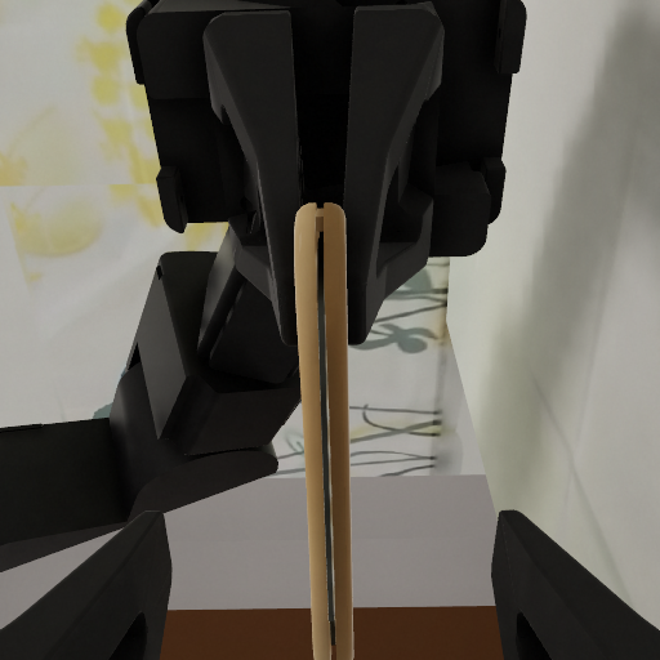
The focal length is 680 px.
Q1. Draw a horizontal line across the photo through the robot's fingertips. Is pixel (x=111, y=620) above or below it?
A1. below

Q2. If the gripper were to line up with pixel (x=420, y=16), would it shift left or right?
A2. right

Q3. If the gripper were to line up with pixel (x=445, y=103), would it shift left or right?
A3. right

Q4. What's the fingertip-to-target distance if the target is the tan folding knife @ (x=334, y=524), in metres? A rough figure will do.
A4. approximately 0.02 m

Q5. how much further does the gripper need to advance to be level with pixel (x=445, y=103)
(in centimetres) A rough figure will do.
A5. approximately 12 cm

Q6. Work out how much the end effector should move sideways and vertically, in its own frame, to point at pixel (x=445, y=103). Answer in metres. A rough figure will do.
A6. right: 0.03 m and up: 0.05 m

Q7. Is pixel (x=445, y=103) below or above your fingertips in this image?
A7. above

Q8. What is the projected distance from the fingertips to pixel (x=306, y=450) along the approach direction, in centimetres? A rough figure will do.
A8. approximately 2 cm

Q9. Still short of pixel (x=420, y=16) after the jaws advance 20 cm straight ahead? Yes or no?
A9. no

